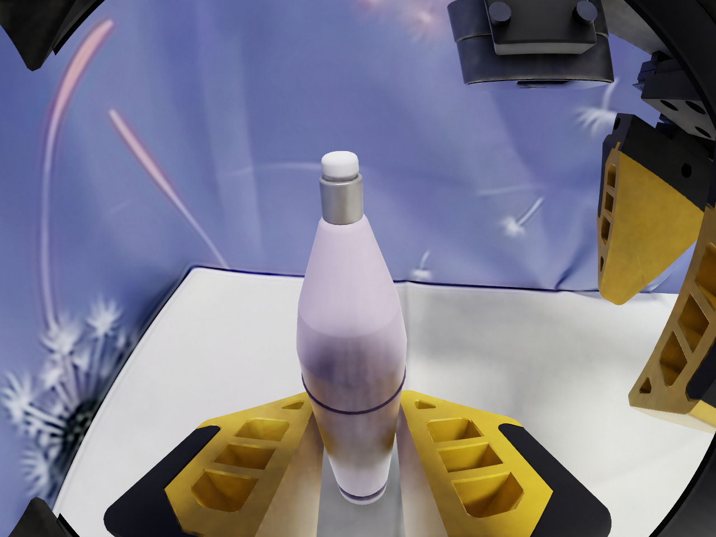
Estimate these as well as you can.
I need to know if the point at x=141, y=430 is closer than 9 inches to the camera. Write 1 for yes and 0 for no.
1
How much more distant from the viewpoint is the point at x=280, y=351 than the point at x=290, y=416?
5 inches
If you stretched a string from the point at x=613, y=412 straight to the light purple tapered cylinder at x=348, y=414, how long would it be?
7 inches
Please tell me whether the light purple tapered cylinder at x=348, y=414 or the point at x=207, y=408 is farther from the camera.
The point at x=207, y=408
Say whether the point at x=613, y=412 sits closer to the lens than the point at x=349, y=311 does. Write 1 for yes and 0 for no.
0
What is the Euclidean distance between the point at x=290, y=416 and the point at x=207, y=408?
5 inches
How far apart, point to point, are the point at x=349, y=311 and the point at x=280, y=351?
6 inches
